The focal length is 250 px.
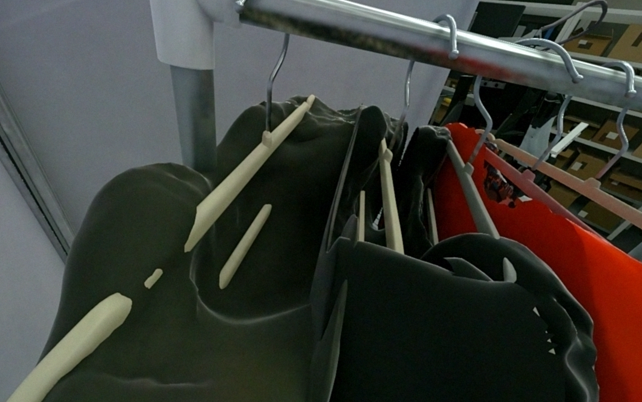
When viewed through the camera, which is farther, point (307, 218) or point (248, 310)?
point (307, 218)

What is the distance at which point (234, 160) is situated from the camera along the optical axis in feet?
0.613

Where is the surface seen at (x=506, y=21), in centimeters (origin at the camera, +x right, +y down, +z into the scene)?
(58.8, -56.6, 79.2)

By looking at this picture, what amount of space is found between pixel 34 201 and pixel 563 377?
570 millimetres

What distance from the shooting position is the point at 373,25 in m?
0.127

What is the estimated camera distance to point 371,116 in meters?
0.209

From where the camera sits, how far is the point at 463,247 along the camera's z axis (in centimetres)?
11.8

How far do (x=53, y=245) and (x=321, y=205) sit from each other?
0.473 meters

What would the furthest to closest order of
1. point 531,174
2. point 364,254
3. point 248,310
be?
point 531,174, point 248,310, point 364,254

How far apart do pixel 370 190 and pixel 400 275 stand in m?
0.210

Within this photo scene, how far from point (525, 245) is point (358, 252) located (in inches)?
6.11

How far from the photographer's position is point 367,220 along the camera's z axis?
27.1 centimetres

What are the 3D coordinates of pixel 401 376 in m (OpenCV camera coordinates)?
(0.021, 0.046, 0.065)

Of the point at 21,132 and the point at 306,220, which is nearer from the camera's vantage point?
the point at 306,220

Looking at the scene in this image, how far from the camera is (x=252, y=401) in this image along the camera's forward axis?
0.205 feet

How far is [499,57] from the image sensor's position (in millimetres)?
141

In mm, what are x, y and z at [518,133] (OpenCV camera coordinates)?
(332, -112, 417)

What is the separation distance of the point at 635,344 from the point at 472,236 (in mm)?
82

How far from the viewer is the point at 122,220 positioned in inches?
3.43

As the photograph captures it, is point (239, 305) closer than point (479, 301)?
No

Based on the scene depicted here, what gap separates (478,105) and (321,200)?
0.471 feet

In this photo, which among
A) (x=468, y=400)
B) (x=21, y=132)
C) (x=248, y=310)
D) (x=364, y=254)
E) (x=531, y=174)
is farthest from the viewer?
(x=21, y=132)

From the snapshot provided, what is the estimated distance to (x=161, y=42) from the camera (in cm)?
12.2
